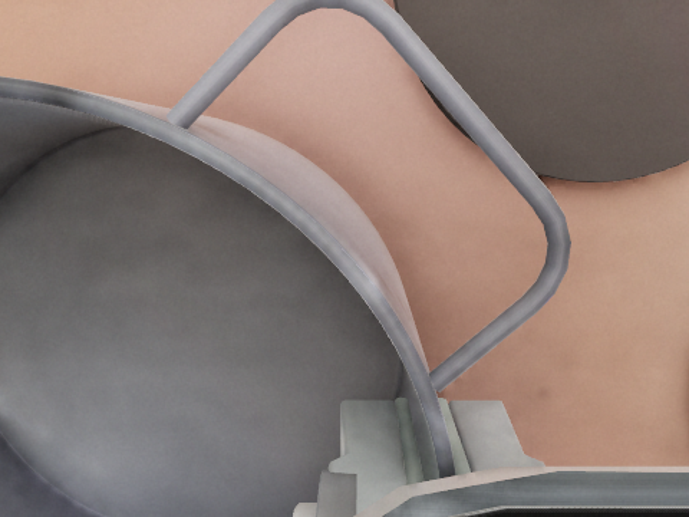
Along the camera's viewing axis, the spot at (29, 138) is 9.8 cm out.
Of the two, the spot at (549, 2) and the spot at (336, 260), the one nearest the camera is the spot at (336, 260).
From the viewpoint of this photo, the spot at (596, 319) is 12.9 cm away.
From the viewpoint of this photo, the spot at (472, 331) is 13.0 cm away.
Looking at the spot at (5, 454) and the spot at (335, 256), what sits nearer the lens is the spot at (335, 256).
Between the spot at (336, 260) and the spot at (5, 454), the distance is 12.4 cm.
